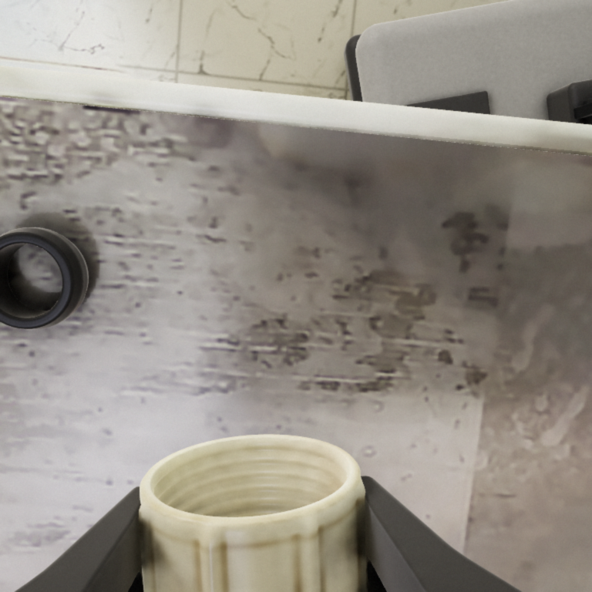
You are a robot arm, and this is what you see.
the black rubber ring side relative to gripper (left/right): left
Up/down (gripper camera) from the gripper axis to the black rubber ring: up
